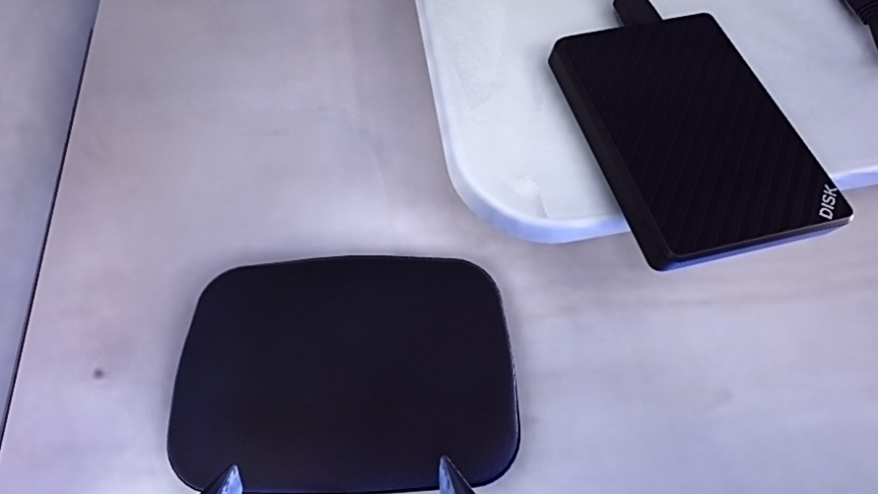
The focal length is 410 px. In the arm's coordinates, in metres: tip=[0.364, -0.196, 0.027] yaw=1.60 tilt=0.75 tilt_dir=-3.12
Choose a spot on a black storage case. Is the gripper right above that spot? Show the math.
Black storage case: pixel (410, 350)
Where the gripper would land: (354, 466)
Gap right in the image ≈ 0.025 m
Gap up in the image ≈ 0.044 m
Image right, in the arm's axes = (cos(yaw), sin(yaw)) = (cos(1.60), sin(1.60)) = (-0.029, 1.000)
Image up, in the arm's axes = (-sin(yaw), cos(yaw)) = (-1.000, -0.029)
Move = gap right · image right + gap up · image up = 0.025 · (-0.029, 1.000) + 0.044 · (-1.000, -0.029) = (-0.045, 0.024) m
Target = tip + move = (0.364, -0.196) + (-0.045, 0.024) = (0.319, -0.172) m
Length of the move = √((-0.045)² + 0.024²) = 0.051 m
Lined up (within 0.02 m)? 0.051 ≥ 0.02, so no
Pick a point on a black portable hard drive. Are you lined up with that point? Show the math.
Black portable hard drive: pixel (683, 106)
Where the gripper would land: (354, 466)
Gap right in the image ≈ 0.145 m
Gap up in the image ≈ 0.136 m
Image right, in the arm's axes = (cos(yaw), sin(yaw)) = (cos(1.60), sin(1.60)) = (-0.029, 1.000)
Image up, in the arm's axes = (-sin(yaw), cos(yaw)) = (-1.000, -0.029)
Move = gap right · image right + gap up · image up = 0.145 · (-0.029, 1.000) + 0.136 · (-1.000, -0.029) = (-0.140, 0.141) m
Target = tip + move = (0.364, -0.196) + (-0.140, 0.141) = (0.224, -0.055) m
Length of the move = √((-0.140)² + 0.141²) = 0.199 m
Lined up (within 0.02 m)? 0.199 ≥ 0.02, so no
